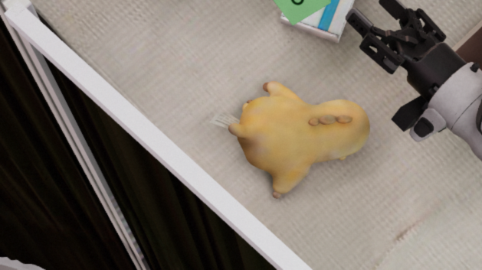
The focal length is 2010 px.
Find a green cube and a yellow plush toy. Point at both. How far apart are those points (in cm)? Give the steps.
Green cube: at (300, 1), depth ≈ 282.3 cm
Yellow plush toy: at (280, 126), depth ≈ 285.5 cm
Offset in the image plane ≈ 17.8 cm
Depth offset = 285.5 - 282.3 = 3.2 cm
Distance = √(offset in the image plane² + depth offset²) = √(17.8² + 3.2²) = 18.1 cm
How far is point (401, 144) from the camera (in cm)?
294.9
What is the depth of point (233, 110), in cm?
297.1
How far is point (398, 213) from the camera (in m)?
2.918
